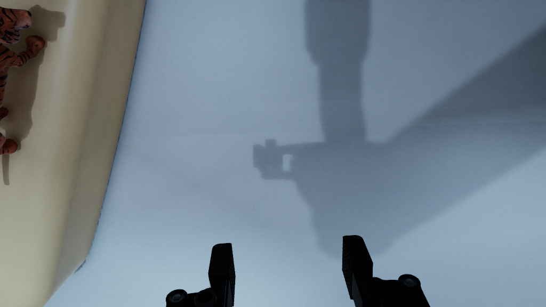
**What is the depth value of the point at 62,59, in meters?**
Around 0.248 m.

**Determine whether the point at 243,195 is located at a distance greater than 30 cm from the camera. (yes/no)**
yes

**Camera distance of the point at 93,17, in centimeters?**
Close to 24.5 cm.

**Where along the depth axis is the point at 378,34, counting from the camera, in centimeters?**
It's 32.6 cm away.

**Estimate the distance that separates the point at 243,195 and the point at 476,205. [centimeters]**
They're about 22.9 cm apart.

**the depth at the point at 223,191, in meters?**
Looks like 0.368 m.

